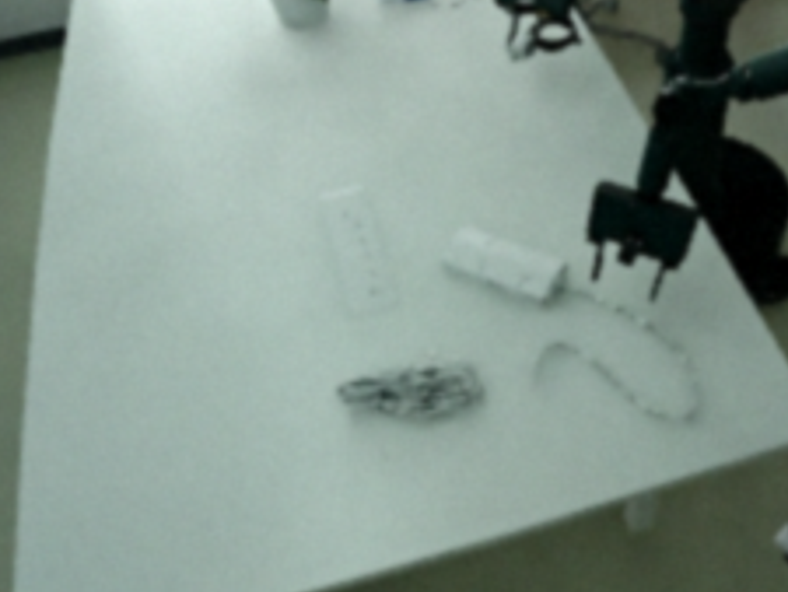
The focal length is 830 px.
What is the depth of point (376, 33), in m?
1.922
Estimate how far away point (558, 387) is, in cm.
131.8
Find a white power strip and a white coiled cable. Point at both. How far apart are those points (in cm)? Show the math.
White power strip: pixel (492, 260), depth ≈ 144.4 cm
White coiled cable: pixel (429, 369), depth ≈ 130.6 cm
Difference across the image ≈ 20.8 cm
Depth difference = 144.4 − 130.6 = 13.8 cm
Distance = √(difference across the image² + depth difference²) = √(20.8² + 13.8²) = 25.0 cm
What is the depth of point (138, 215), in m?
1.626
